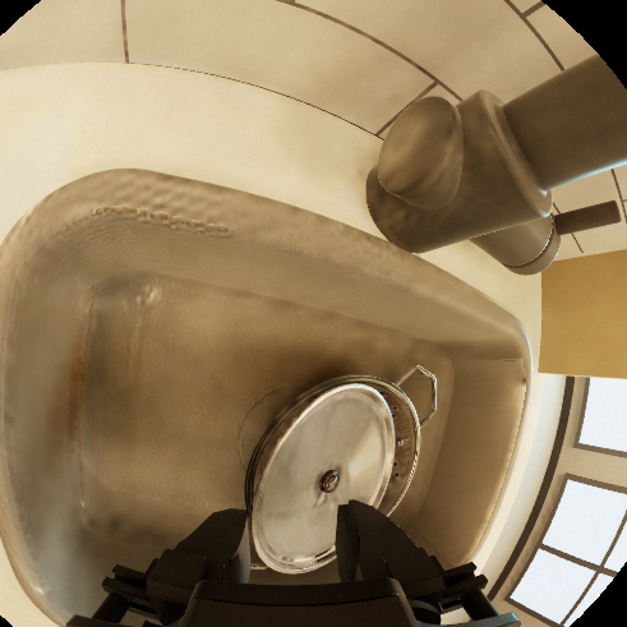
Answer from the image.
dist pixel (503, 337) to the silver pot lid at (346, 461) = 4 in.
farther target (the silver pot lid at (346, 461), the tap spout at (538, 121)) = The silver pot lid.
est. distance the tap spout at (538, 121) to the tap lever at (593, 220) = 2 in.
depth of the tap lever at (593, 220) = 2 in.
